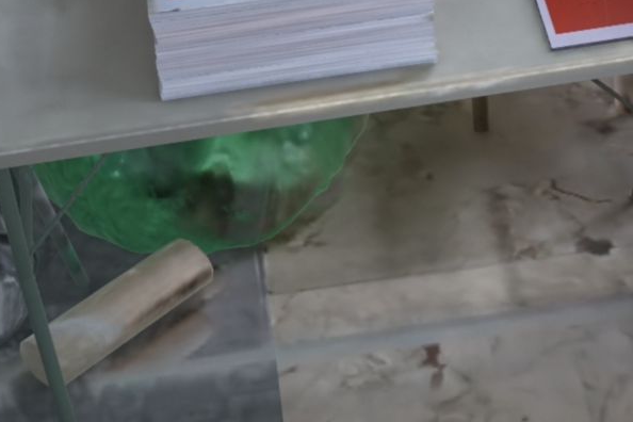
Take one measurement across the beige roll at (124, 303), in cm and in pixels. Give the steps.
Physical span: about 9.8 cm
Endpoints: (109, 282), (142, 329)
Apparent span = sqrt((142 - 109)^2 + (329 - 282)^2) = 57 px
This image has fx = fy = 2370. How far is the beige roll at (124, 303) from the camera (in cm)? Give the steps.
Depth = focal length * physical span / apparent span = 2370 * 9.8 / 57 = 407.5 cm
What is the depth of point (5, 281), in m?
3.91
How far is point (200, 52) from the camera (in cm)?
324.5
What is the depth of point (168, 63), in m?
3.25
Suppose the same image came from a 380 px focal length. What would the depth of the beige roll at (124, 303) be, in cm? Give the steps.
Depth = focal length * physical span / apparent span = 380 * 9.8 / 57 = 65.3 cm
